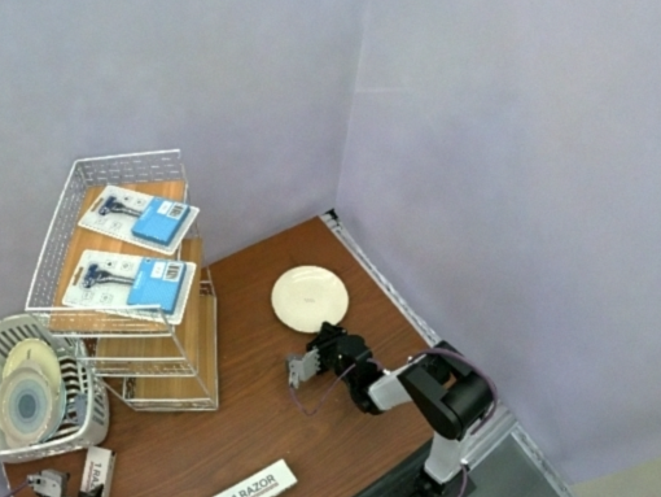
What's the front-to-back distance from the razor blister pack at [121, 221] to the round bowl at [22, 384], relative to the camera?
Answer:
11.4 cm.
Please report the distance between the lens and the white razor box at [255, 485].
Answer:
68.1 cm.
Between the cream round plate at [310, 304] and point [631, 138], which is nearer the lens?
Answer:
Point [631, 138].
